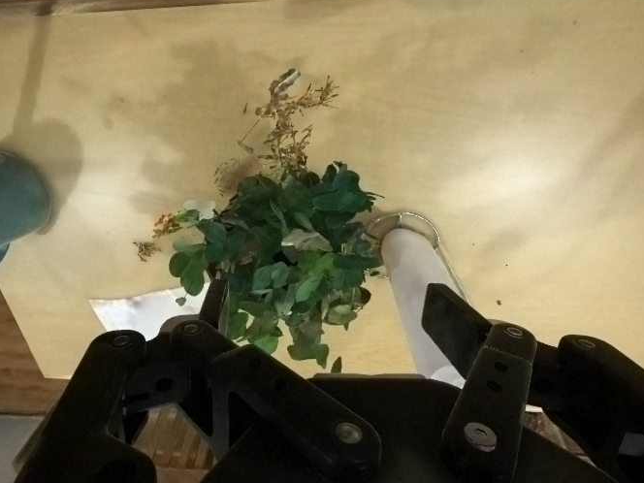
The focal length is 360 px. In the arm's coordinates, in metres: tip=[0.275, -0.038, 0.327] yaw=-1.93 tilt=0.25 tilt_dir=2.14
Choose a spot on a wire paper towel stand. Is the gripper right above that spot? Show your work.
Wire paper towel stand: at (419, 216)
Where the gripper would land: (324, 120)
Error right in the image ≈ 0.162 m
Error up in the image ≈ -0.132 m
Image right, in the arm's axes = (cos(yaw), sin(yaw)) = (cos(-1.93), sin(-1.93)) = (-0.352, -0.936)
Image up, in the arm's axes = (-sin(yaw), cos(yaw)) = (0.936, -0.352)
Move = error right × image right + error up × image up = 0.162 × (-0.352, -0.936) + (-0.132) × (0.936, -0.352) = (-0.181, -0.105) m
New position = tip + move = (0.275, -0.038) + (-0.181, -0.105) = (0.094, -0.143) m
Distance to move = √((-0.181)² + (-0.105)²) = 0.209 m
Lined up (within 0.02 m)? 0.209 ≥ 0.02, so no
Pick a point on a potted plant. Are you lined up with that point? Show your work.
Potted plant: at (320, 268)
Where the gripper would land: (324, 120)
Error right in the image ≈ 0.009 m
Error up in the image ≈ -0.107 m
Image right, in the arm's axes = (cos(yaw), sin(yaw)) = (cos(-1.93), sin(-1.93)) = (-0.352, -0.936)
Image up, in the arm's axes = (-sin(yaw), cos(yaw)) = (0.936, -0.352)
Move = error right × image right + error up × image up = 0.009 × (-0.352, -0.936) + (-0.107) × (0.936, -0.352) = (-0.103, 0.029) m
New position = tip + move = (0.275, -0.038) + (-0.103, 0.029) = (0.172, -0.009) m
Distance to move = √((-0.103)² + 0.029²) = 0.107 m
Lined up (within 0.02 m)? 0.107 ≥ 0.02, so no
